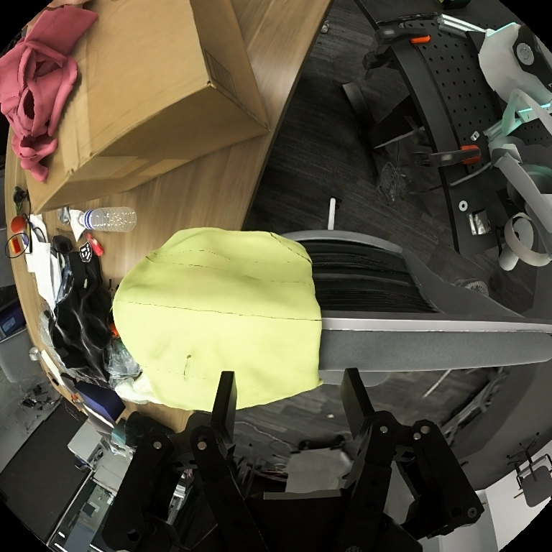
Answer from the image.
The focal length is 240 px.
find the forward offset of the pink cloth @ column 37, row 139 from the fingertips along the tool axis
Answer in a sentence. That'd be 5.9 inches.
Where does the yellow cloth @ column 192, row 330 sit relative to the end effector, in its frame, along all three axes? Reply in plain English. 2.5 inches to the left, 0.5 inches up and 1.0 inches forward in the gripper frame.
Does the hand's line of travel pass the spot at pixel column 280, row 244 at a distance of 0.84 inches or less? No.
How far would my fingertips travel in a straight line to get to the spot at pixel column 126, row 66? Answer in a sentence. The spot at pixel column 126, row 66 is 12.5 inches away.
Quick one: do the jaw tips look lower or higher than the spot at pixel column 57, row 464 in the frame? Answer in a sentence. In the frame, the jaw tips appear higher than the spot at pixel column 57, row 464.
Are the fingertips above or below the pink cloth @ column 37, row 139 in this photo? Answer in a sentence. The fingertips appear below the pink cloth @ column 37, row 139 in the photo.
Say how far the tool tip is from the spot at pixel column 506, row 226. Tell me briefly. 16.0 inches in a straight line.
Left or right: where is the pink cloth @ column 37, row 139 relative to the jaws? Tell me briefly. left
